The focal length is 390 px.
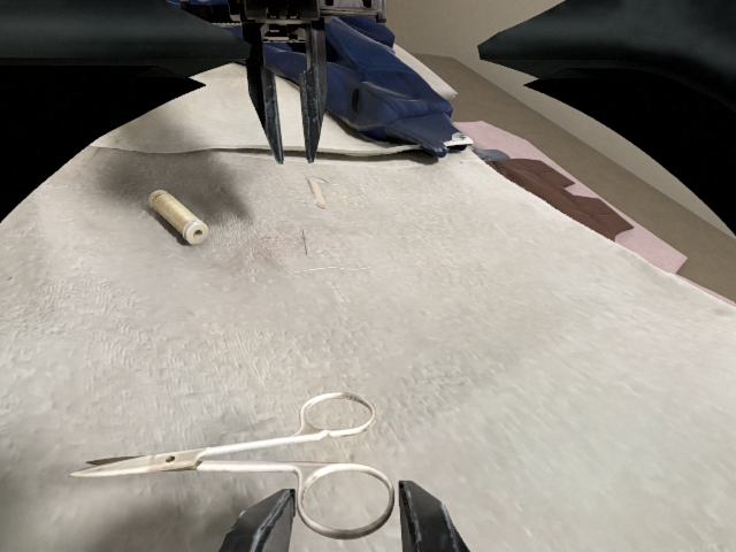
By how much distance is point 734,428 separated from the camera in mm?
219

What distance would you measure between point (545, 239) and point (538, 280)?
0.229ft

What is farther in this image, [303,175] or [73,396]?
[303,175]

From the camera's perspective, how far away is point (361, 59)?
0.551m

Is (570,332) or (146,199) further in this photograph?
(146,199)

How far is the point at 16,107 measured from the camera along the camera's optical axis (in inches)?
0.53

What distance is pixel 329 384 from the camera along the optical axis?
215mm

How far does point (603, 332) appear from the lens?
27.7 centimetres

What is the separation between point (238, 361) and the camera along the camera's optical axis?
0.712 feet

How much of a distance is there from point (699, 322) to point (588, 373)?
0.457 ft

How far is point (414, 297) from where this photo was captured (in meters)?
0.291

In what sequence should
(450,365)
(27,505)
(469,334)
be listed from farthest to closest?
(469,334) > (450,365) > (27,505)

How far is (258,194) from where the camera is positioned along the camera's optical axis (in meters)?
0.354

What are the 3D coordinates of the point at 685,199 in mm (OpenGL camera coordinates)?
(1109, 267, -1352)

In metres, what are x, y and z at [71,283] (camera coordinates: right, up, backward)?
(-0.175, -0.004, -0.229)

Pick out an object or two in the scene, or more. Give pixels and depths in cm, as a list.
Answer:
- small silver scissors (127, 466): 10.2 cm
- pale yellow thread spool (163, 204): 29.2 cm

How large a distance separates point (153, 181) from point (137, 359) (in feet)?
0.642

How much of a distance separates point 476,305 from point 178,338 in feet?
0.671
